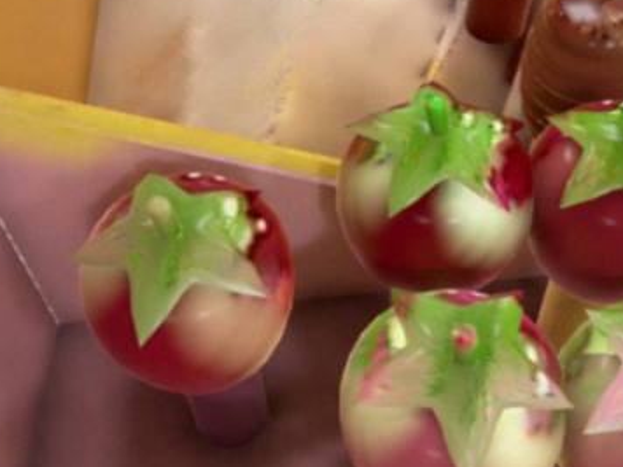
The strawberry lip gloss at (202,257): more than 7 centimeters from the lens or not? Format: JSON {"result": true}
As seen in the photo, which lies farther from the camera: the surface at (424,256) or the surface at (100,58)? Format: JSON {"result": "surface at (100,58)"}
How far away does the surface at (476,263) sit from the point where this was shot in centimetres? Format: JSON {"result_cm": 15.4}
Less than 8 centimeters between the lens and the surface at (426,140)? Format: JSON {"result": false}
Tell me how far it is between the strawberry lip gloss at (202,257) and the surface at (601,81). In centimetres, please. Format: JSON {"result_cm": 8.9}
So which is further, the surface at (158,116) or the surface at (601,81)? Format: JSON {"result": "surface at (158,116)"}
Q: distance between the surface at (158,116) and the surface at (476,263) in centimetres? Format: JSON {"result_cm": 11.7}
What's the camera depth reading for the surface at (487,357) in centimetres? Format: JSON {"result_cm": 12.9}
